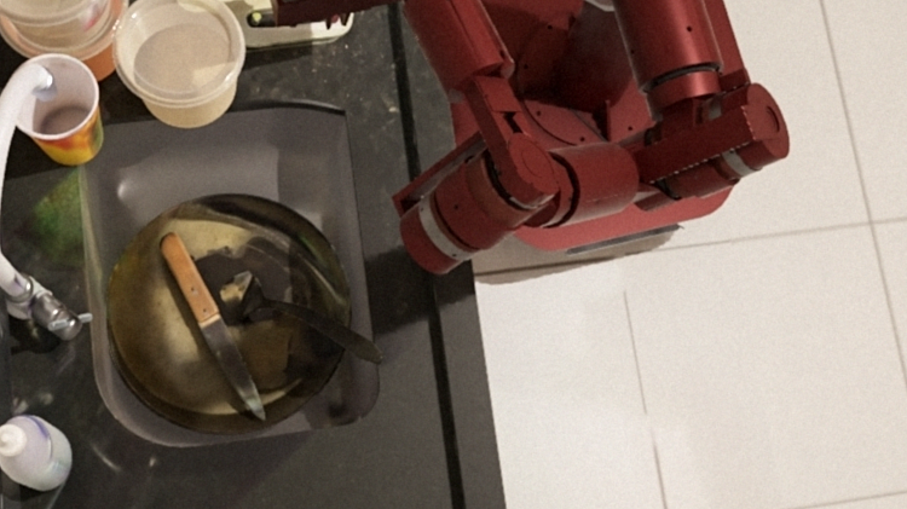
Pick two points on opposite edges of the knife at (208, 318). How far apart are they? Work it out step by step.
True size: about 24.1 cm
Edges: (166, 234), (259, 418)
Size in the image = sqrt((259 - 166)^2 + (418 - 234)^2) = 206 px
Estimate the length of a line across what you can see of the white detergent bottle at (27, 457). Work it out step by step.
True size: about 6.5 cm
Edges: (14, 479), (50, 424)
Size in the image = sqrt((50 - 14)^2 + (479 - 424)^2) = 66 px
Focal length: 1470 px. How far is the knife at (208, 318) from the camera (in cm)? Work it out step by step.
Distance = focal length * true size / size in the image = 1470 * 24.1 / 206 = 172.0 cm
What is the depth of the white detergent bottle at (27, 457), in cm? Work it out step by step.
Distance = focal length * true size / size in the image = 1470 * 6.5 / 66 = 144.8 cm
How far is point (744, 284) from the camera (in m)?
2.73
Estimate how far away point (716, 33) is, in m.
2.61
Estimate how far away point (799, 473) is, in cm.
264.9
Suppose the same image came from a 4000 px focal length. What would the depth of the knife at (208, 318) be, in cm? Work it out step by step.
Distance = focal length * true size / size in the image = 4000 * 24.1 / 206 = 468.0 cm
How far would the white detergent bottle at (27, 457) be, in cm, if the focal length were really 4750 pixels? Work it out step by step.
Distance = focal length * true size / size in the image = 4750 * 6.5 / 66 = 467.8 cm
